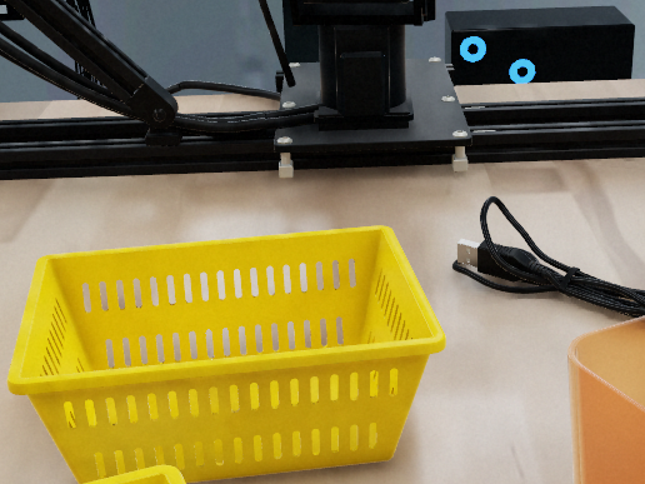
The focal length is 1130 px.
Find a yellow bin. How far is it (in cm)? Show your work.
Position in the image: (208, 420)
Edge pixels: (7, 378), (446, 339)
Apparent span = sqrt((446 - 7)**2 + (378 - 339)**2) = 441 px
Real span ~ 15.1 cm
Distance = focal length * real span / apparent span = 1130 * 15.1 / 441 = 38.7 cm
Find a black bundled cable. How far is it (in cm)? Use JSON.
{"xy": [488, 262], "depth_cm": 56.4}
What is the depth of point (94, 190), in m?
0.721
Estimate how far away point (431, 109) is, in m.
0.771
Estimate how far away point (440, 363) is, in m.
0.499
